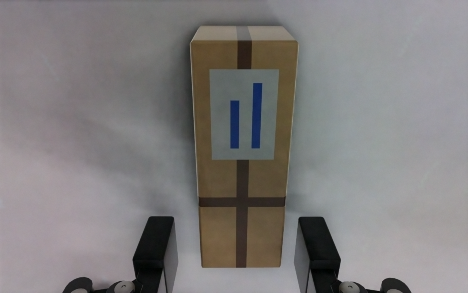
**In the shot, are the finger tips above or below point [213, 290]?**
Above.

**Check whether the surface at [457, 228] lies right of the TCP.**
Yep.

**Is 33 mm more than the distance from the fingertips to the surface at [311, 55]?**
Nope.

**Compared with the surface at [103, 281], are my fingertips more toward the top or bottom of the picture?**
Top.

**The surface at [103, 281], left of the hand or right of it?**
Left.

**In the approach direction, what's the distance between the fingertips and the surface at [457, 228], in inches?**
0.7 in.

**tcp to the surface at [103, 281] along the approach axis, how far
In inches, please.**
0.6 in.

